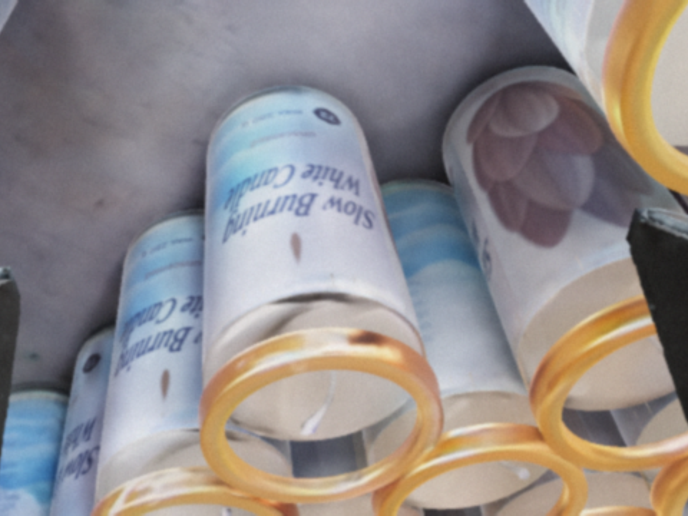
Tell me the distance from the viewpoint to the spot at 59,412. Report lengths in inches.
It's 14.9 inches away.

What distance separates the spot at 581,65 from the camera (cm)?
17.6 centimeters.

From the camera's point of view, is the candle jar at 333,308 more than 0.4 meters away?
No.

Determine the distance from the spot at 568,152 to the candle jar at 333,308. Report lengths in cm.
About 10.4 centimeters, straight-line.

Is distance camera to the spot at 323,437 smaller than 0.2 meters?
No.

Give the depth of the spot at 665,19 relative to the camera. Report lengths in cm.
Maybe 14.3 centimeters.

